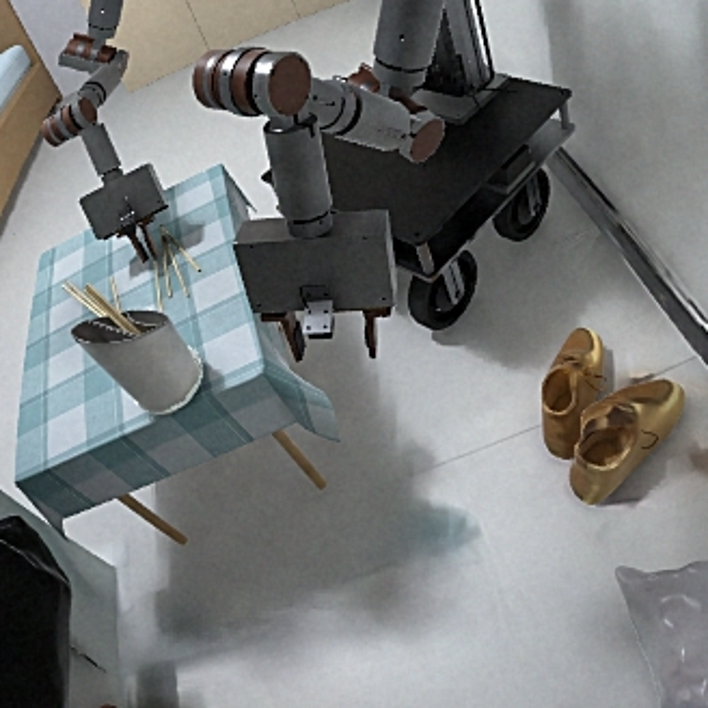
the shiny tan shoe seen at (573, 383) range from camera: 1091mm
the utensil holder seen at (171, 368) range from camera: 856mm
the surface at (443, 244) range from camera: 1176mm
